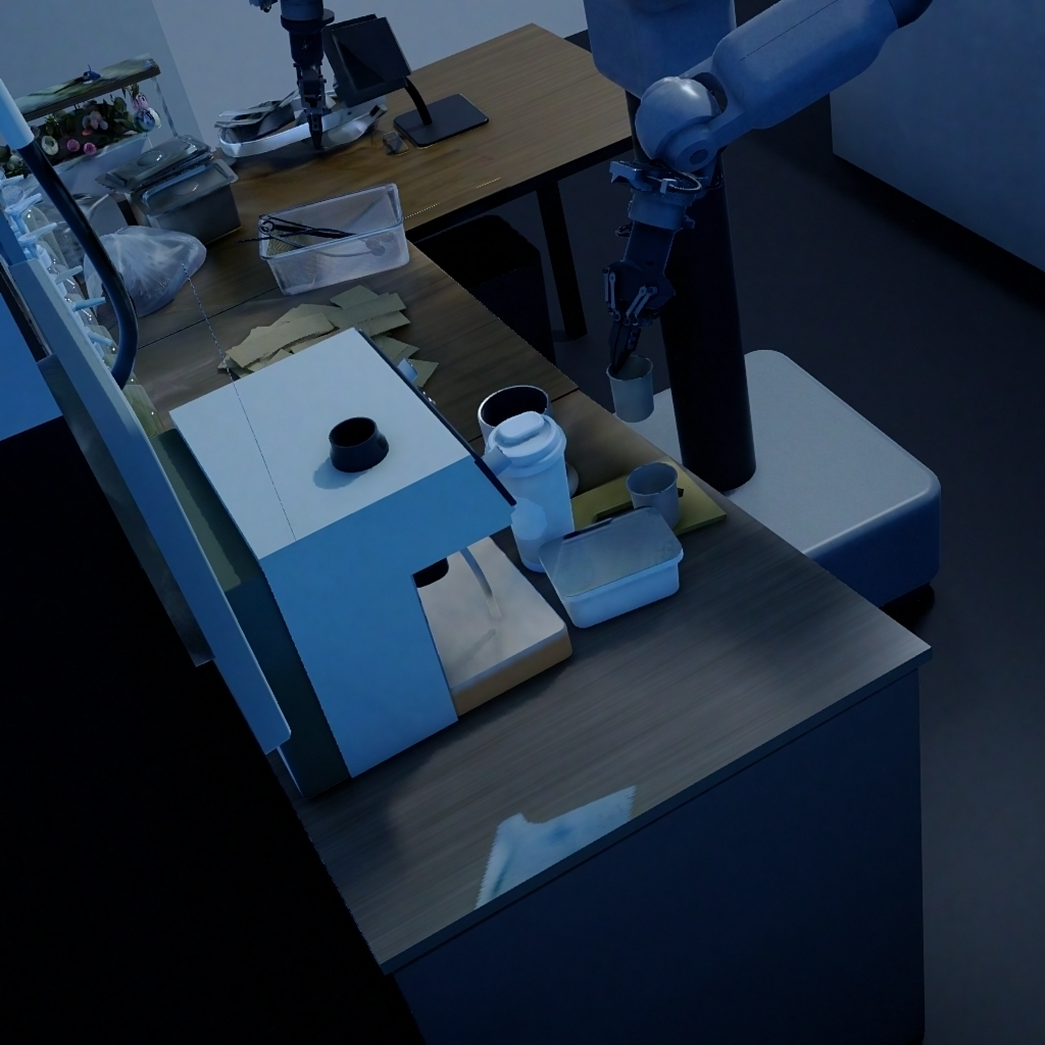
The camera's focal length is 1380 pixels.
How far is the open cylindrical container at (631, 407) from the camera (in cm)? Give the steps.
Actual size: about 4.9 cm
Opposite edges: (611, 389), (653, 388)
Size in pixels = sqrt((653 - 611)^2 + (389 - 388)^2) = 42 px
Distance from the camera = focal length * actual size / size in pixels = 1380 * 4.9 / 42 = 161.0 cm
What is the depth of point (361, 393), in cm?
139.3
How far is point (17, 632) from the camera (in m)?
2.92
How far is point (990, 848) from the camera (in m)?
2.08
